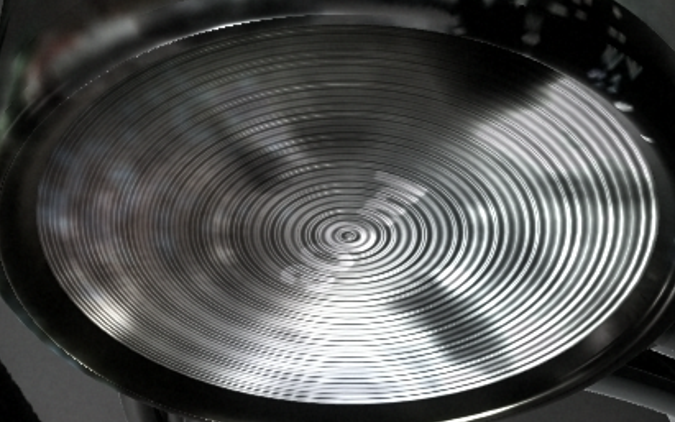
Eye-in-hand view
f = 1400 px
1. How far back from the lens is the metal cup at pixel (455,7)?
I'd estimate 8.7 centimeters.
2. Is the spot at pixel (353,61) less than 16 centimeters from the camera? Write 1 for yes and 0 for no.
1
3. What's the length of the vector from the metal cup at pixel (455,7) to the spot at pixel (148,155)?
Roughly 2.7 centimeters.
